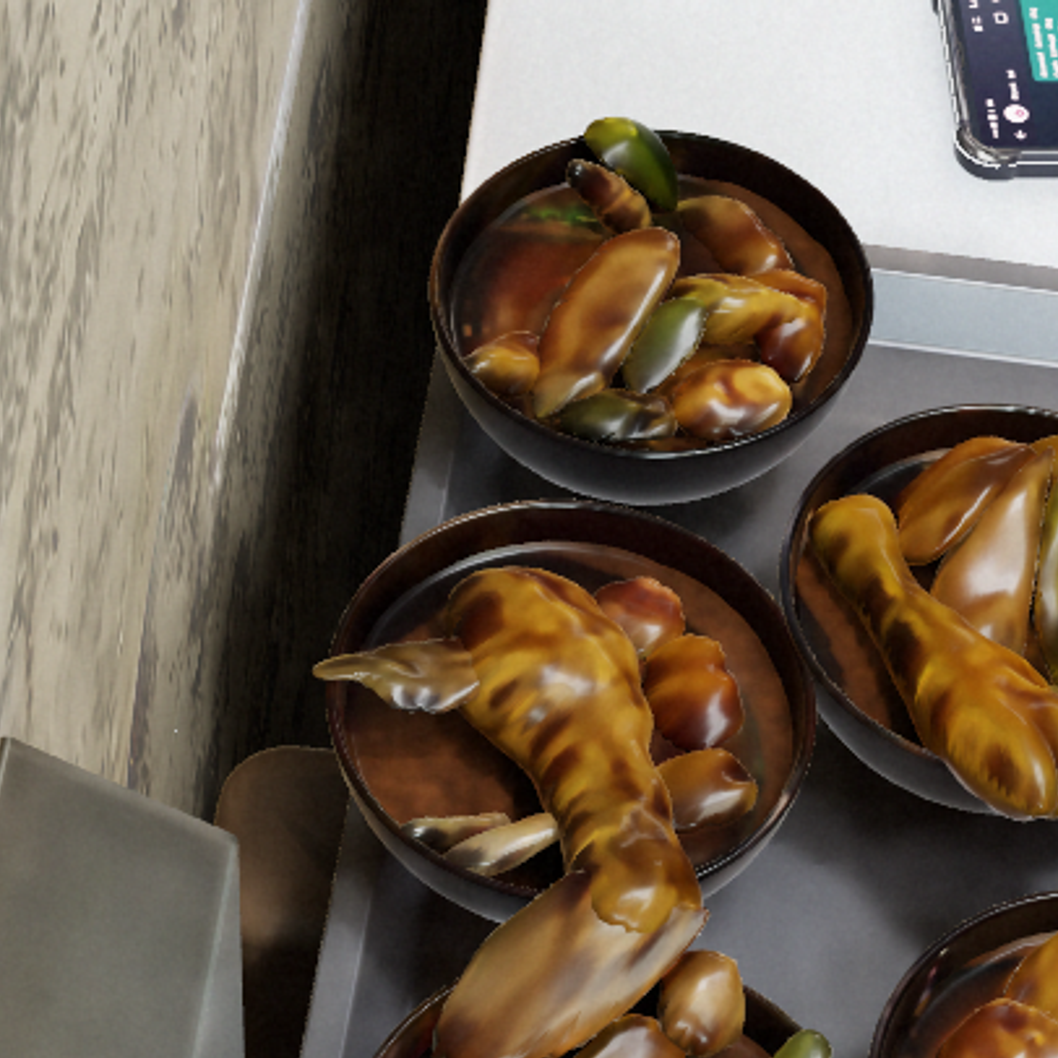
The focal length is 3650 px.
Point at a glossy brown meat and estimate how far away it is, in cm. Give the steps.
Pixel: (994, 697)
Endpoints: (917, 732), (1000, 645)
Apparent span = √((1000 - 917)² + (732 - 645)²) = 120 px
Physical span ≈ 2.7 cm
Distance from the camera = focal length · physical span / apparent span = 3650 · 2.7 / 120 = 82.1 cm
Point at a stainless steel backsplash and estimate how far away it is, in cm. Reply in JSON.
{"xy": [108, 986], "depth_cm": 67.8}
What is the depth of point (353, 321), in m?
1.42
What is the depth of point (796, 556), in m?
0.84
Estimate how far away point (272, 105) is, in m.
1.06
